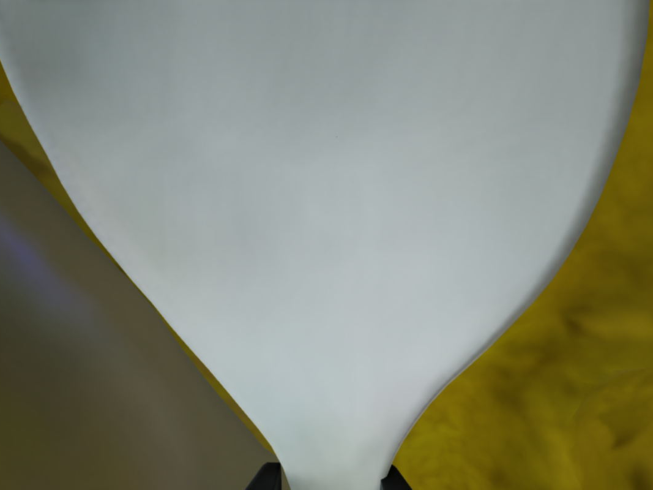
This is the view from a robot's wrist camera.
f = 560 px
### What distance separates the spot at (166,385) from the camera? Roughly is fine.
About 14 cm.

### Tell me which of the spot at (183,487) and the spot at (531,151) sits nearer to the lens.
The spot at (531,151), it seems.

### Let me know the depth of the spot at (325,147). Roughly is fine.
Roughly 7 cm.

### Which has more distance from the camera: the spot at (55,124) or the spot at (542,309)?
The more distant is the spot at (542,309).

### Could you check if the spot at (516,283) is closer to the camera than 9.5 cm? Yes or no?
Yes

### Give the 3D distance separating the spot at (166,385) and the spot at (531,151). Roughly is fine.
My estimate is 11 cm.

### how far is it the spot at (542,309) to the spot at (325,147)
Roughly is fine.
About 7 cm, straight-line.

